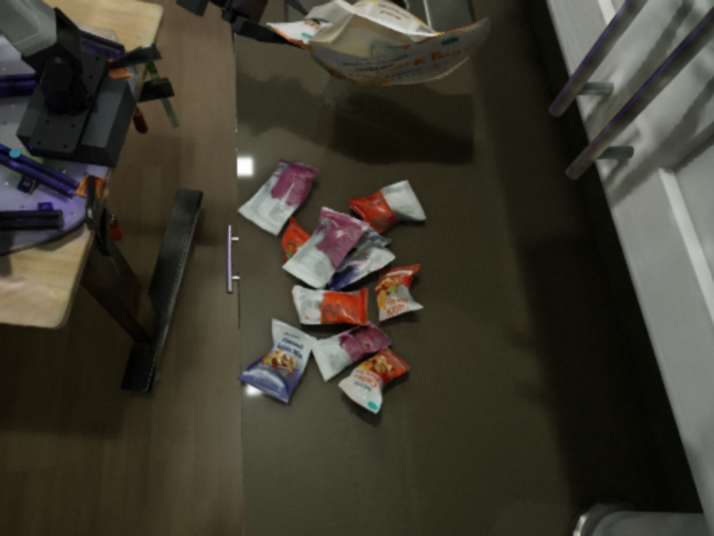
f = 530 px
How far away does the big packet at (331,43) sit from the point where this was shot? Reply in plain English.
From where the picture was taken, the big packet at (331,43) is about 90.2 centimetres away.
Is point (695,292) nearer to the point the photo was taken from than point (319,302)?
Yes.
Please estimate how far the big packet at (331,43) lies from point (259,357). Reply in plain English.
A string stretched from the big packet at (331,43) to point (259,357) would measure 53.7 centimetres.
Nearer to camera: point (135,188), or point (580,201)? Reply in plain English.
In this photo, of point (135,188) and point (580,201), the one closer to the camera is point (580,201).
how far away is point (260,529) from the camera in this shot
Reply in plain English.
From the lens, point (260,529) is about 68.2 centimetres away.
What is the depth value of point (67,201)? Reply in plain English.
In camera coordinates, point (67,201) has a depth of 87.2 centimetres.
